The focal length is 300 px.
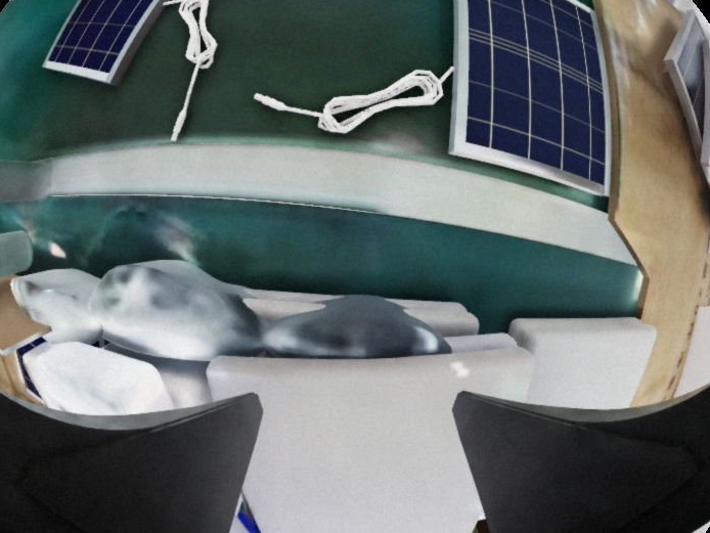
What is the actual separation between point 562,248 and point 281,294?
9.17 inches

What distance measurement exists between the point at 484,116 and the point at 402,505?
0.291 m

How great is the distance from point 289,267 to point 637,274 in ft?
1.161

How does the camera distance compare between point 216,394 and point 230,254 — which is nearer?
point 216,394

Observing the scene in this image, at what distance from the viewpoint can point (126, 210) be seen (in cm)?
20.4

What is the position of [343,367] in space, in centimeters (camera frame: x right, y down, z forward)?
(-0.6, 5.1, 14.5)

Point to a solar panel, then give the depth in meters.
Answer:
(556, 133), 0.199 meters

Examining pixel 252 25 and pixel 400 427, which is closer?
pixel 400 427

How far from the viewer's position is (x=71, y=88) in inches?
7.26

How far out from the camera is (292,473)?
153 millimetres

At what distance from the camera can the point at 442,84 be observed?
203 millimetres

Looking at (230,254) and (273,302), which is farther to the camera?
(230,254)

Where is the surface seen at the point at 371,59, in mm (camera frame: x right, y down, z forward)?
(14, -162, 199)

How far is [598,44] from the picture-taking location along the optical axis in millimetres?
177

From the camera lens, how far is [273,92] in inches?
7.96

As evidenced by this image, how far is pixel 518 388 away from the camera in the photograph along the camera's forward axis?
144 mm

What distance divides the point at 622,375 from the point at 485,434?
10.20 inches

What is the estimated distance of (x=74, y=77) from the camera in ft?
0.596
